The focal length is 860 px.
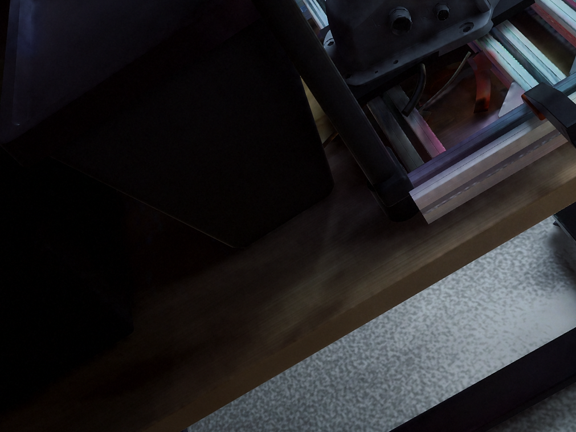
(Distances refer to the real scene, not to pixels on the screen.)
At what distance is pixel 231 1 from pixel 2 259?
1.083ft

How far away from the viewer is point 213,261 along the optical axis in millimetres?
916

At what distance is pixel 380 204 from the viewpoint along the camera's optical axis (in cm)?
80.6

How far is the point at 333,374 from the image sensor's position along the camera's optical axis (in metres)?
1.66

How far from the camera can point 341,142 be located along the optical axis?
940 mm

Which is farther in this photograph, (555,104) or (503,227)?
(503,227)

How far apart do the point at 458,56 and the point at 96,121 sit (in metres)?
0.41

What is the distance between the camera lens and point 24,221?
840mm

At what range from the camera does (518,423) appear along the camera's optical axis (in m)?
1.40

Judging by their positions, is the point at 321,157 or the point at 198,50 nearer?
the point at 198,50

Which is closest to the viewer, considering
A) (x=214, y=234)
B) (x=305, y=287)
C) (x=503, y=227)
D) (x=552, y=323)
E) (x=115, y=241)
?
(x=503, y=227)

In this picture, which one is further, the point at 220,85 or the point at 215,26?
the point at 220,85

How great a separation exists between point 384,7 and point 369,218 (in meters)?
0.21

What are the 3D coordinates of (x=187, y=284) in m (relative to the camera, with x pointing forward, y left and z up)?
(0.912, 0.107, -0.072)

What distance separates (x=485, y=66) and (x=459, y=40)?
38 mm

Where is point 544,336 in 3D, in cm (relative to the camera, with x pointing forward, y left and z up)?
(148.5, -44.4, -20.9)

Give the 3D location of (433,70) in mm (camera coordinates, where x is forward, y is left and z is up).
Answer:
(940, -160, 159)

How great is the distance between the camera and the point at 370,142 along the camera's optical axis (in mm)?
752

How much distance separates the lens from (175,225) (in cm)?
99.4

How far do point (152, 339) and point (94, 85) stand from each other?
28.5 centimetres

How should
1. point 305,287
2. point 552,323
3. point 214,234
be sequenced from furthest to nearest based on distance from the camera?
point 552,323, point 214,234, point 305,287

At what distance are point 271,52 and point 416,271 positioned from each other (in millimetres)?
234

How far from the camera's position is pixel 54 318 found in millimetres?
863
